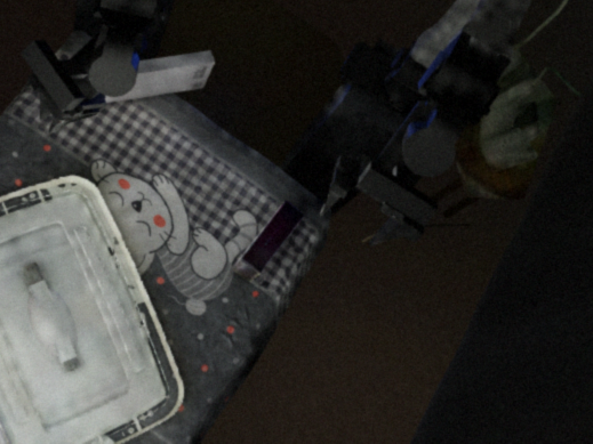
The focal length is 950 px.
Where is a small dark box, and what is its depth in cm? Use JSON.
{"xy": [288, 223], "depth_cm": 140.2}
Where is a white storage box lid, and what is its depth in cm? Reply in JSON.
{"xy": [49, 307], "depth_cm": 135.3}
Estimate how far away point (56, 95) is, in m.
1.15
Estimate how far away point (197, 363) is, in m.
1.38
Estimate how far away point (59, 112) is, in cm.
120.7
